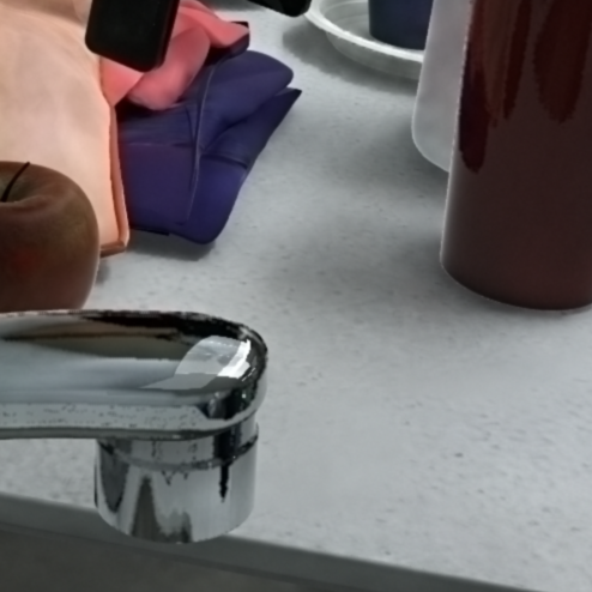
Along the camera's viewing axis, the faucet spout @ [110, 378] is 7.2 in out.
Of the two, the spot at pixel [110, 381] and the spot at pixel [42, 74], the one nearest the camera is the spot at pixel [110, 381].
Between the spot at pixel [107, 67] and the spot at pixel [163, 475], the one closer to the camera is the spot at pixel [163, 475].
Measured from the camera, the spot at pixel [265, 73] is 28.9 in away.
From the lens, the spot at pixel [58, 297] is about 18.3 in away.
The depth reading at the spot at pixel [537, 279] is 21.8 in.
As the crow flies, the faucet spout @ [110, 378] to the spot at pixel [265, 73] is 22.2 in.
